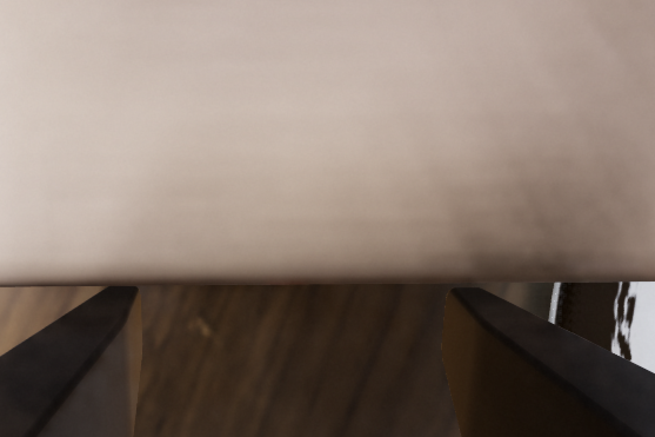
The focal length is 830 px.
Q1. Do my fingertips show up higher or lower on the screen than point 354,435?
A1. The fingertips are higher in the picture.

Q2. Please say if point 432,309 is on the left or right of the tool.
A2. Right!

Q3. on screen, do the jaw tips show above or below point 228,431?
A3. The jaw tips appear above point 228,431 in the image.

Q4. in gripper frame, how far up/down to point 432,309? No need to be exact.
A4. It's 3 cm down.

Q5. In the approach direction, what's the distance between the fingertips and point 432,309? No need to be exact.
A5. About 5 cm along the axis.

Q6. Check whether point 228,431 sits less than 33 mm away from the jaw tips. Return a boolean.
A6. false

